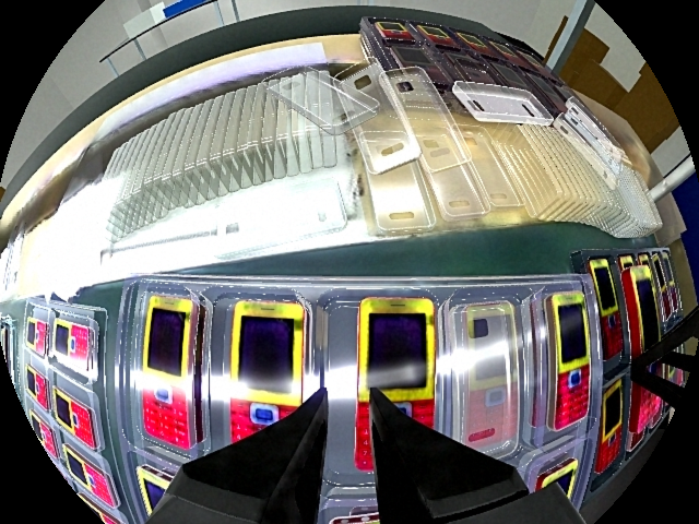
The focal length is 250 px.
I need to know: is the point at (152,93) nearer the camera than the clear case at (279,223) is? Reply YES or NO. NO.
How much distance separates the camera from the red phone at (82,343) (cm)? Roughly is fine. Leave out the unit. 15
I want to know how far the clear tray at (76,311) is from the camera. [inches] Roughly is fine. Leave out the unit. 6
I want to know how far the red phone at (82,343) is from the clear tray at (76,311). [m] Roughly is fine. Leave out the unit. 0.04
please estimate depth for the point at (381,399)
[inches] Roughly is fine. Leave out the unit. 3
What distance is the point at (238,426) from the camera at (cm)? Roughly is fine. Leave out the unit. 13
